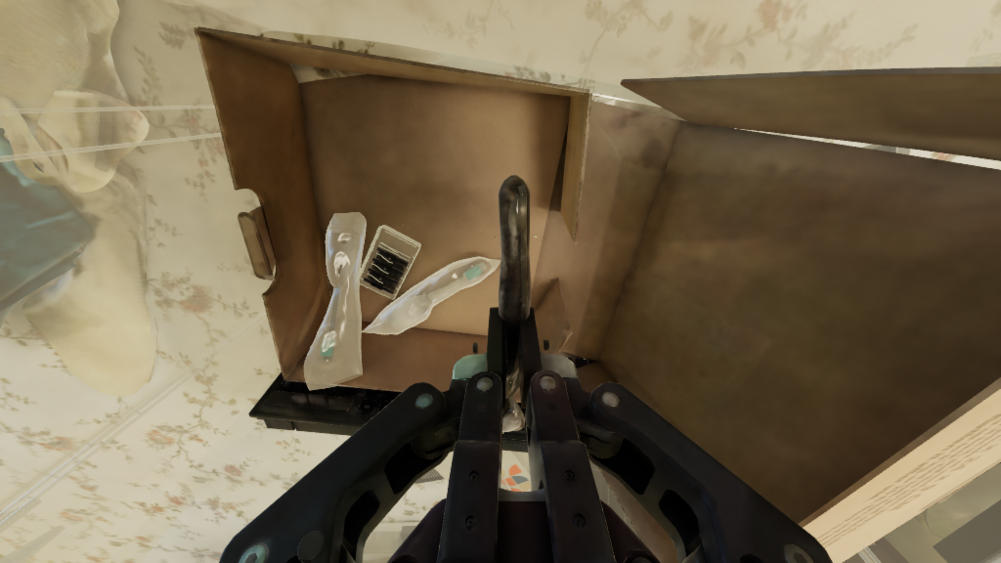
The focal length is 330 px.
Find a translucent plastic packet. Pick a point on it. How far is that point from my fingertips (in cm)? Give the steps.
Where the fingertips would meet: at (511, 324), depth: about 14.9 cm
Translucent plastic packet: at (466, 273), depth: about 34.4 cm
Ahead = object depth - fingertip depth = 34.4 - 14.9 = 19.5 cm
Right of the fingertips: about -4.0 cm
Down from the fingertips: about -2.8 cm
Distance = sqrt(ahead^2 + right^2 + down^2) = sqrt(19.5^2 + (-4.0)^2 + (-2.8)^2) = 20.1 cm
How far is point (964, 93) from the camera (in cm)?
11.1
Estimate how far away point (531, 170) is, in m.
0.32
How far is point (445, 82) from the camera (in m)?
0.29
